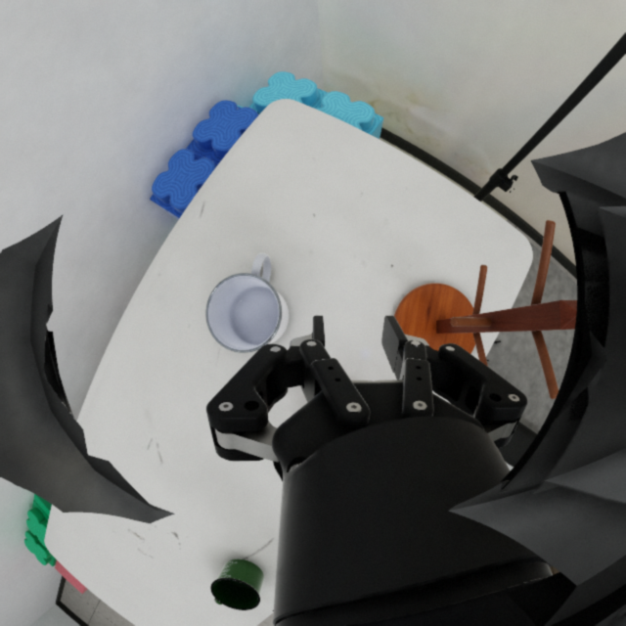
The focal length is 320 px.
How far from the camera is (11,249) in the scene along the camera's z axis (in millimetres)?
10

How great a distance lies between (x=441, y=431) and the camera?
0.235ft

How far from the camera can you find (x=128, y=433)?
1.715 feet

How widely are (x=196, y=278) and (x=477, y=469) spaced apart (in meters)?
0.537

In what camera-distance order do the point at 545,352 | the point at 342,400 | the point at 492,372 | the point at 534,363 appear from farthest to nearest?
the point at 534,363
the point at 545,352
the point at 492,372
the point at 342,400

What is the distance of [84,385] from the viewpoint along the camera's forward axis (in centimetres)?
76.2

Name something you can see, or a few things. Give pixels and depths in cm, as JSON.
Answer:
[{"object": "brown wooden mug tree", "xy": [421, 309], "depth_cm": 48.1}, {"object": "green mug", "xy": [244, 592], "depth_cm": 46.3}, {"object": "white mug", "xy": [242, 308], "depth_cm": 51.6}]

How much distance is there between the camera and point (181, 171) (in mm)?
591

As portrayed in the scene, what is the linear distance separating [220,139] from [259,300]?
1.230 ft

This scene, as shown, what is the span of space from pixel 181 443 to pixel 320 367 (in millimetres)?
500

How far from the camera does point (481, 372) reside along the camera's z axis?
0.136 metres

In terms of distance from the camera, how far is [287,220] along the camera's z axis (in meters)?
0.523

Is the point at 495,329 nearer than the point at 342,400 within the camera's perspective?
No

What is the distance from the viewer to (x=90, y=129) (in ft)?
1.257

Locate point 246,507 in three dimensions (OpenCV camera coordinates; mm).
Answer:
(-121, 356, 499)

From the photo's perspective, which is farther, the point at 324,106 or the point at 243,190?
the point at 324,106

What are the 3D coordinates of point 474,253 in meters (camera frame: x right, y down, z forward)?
(0.282, -0.103, 0.497)

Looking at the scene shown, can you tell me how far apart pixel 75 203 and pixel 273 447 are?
605 mm
